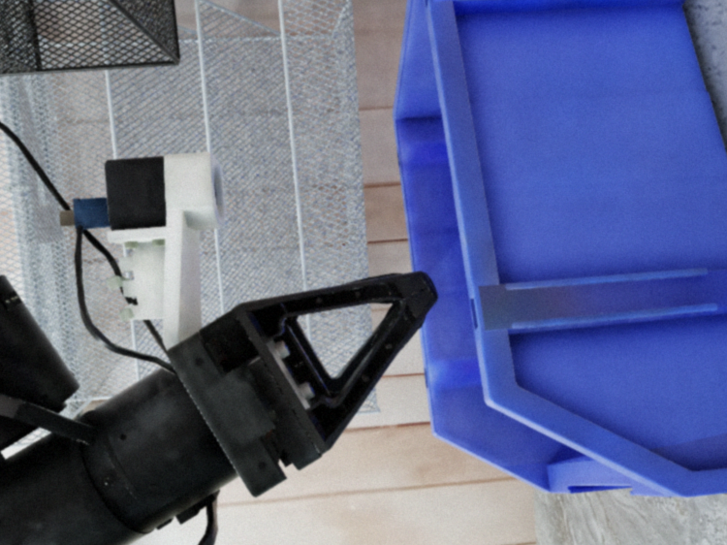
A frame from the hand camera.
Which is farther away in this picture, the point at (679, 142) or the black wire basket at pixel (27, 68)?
black wire basket at pixel (27, 68)

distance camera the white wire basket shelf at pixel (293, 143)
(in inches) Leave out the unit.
18.7

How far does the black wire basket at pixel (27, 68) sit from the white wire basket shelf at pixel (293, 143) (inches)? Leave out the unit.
7.3

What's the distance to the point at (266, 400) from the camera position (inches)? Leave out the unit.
9.9

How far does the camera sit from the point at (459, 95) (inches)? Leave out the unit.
9.8

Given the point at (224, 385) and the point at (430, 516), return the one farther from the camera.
point at (430, 516)

